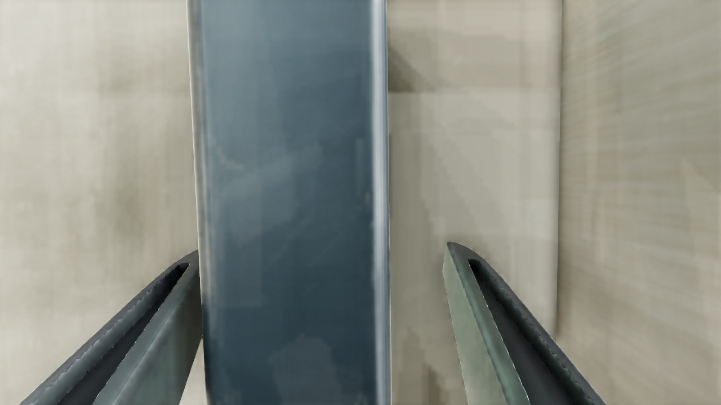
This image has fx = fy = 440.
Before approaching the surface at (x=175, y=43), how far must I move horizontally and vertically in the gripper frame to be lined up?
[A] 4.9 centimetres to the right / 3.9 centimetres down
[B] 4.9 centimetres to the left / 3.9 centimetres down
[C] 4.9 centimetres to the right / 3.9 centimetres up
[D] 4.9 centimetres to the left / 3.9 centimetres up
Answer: D
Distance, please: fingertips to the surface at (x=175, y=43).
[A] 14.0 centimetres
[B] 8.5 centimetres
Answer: B
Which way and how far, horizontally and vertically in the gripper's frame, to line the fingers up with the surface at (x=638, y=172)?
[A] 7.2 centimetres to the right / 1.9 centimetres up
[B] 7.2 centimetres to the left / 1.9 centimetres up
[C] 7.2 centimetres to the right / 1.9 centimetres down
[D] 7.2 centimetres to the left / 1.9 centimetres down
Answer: A
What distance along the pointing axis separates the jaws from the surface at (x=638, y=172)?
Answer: 1.0 centimetres
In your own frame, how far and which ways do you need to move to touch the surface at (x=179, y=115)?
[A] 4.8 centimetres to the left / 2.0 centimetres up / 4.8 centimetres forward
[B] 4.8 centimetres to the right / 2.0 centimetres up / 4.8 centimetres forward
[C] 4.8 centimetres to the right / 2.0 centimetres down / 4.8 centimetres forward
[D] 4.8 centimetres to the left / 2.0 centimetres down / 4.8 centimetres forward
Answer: A
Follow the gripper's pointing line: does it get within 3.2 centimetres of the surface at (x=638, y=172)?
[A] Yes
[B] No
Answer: B
